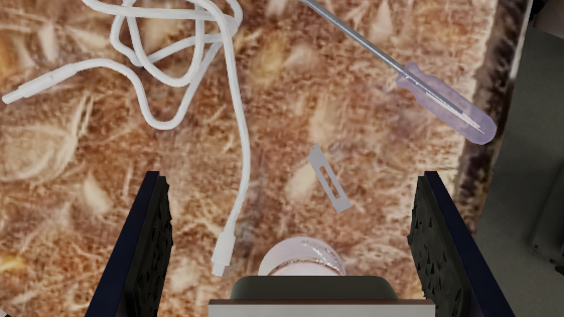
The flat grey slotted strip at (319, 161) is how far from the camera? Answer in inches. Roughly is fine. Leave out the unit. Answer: 14
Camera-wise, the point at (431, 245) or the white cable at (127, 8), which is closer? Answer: point at (431, 245)
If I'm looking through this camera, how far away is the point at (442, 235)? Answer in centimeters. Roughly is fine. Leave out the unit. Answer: 16
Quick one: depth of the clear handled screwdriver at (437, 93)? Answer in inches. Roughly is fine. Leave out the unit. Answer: 13
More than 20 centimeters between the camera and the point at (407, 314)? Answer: no
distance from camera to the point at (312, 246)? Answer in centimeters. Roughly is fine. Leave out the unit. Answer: 36
